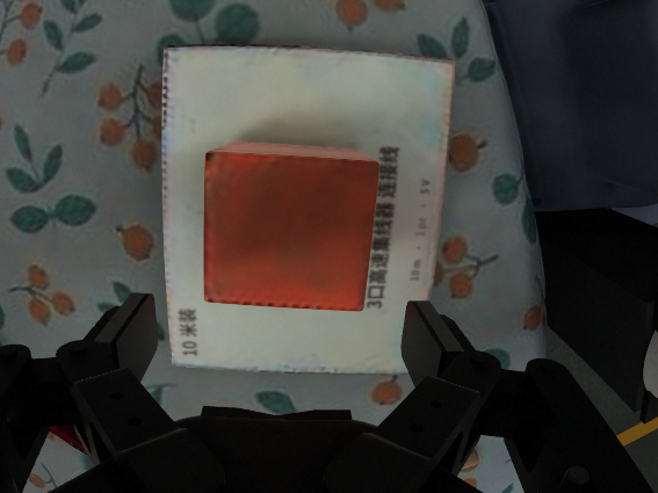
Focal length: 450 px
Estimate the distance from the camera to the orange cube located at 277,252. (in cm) 19.1
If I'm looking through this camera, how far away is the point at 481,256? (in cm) 32.2
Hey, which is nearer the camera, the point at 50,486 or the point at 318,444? point at 318,444
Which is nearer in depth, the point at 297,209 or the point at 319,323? point at 297,209
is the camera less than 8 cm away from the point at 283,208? No.
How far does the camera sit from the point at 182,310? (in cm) 26.8
